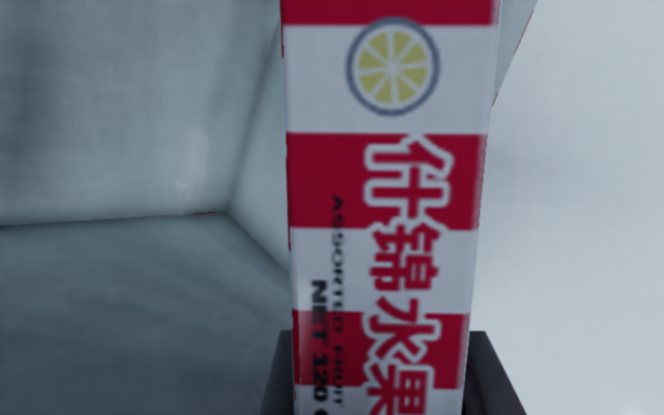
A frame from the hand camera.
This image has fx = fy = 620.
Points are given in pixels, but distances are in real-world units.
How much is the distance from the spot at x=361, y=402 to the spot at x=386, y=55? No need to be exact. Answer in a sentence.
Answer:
I'd say 0.05 meters.
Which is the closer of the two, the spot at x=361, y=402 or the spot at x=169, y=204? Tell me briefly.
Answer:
The spot at x=361, y=402, it seems.
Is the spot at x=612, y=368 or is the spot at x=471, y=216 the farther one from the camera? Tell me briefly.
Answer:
Probably the spot at x=612, y=368.
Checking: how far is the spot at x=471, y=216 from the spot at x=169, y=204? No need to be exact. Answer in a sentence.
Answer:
It's about 0.26 meters.
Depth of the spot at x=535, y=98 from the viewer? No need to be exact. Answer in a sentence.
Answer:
I'd say 0.21 meters.
